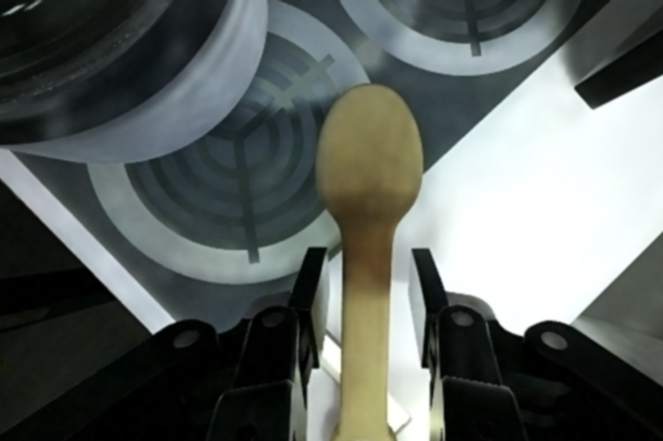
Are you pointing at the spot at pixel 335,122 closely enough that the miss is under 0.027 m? No
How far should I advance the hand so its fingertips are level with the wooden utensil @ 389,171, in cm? 1.4 cm
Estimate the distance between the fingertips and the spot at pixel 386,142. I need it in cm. 5.0 cm
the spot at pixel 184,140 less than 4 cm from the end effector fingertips No
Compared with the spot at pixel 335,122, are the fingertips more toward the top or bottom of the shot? Bottom
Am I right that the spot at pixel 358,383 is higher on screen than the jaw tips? No
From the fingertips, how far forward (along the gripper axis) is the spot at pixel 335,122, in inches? 0.9 in
